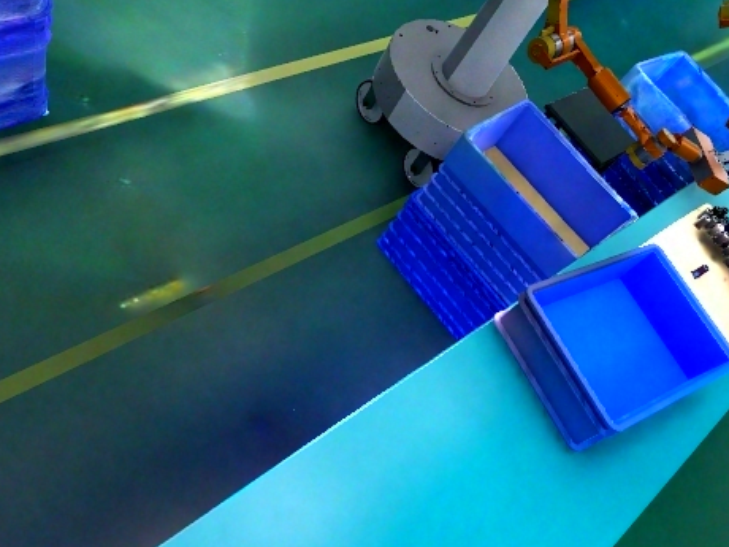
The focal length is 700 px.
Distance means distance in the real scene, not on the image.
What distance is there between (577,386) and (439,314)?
111.3 centimetres

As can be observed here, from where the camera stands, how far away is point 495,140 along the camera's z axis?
7.341ft

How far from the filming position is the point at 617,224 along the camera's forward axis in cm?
211.6

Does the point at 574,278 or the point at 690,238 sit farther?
the point at 690,238

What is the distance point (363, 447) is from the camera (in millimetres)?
1076

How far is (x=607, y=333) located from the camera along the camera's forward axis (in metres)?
1.416

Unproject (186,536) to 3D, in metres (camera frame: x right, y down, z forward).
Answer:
(-0.235, 0.347, 0.902)

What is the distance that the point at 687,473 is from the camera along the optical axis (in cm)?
133.1

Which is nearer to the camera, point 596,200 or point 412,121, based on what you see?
point 596,200

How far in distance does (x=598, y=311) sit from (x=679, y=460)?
320 millimetres

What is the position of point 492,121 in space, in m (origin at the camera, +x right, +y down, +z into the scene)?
(0.360, -0.429, 2.033)

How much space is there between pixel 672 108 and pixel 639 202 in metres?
0.369

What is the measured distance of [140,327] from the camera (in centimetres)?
187.1

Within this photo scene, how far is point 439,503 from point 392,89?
1609 millimetres

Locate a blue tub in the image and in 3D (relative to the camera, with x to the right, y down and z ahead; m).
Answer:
(653, 346), at (0.590, 0.150, 1.451)

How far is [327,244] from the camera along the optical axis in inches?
89.89

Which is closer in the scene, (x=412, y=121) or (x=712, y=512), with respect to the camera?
(x=712, y=512)

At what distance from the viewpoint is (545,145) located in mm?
2164

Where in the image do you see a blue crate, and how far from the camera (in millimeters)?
(536, 249), 1929 millimeters
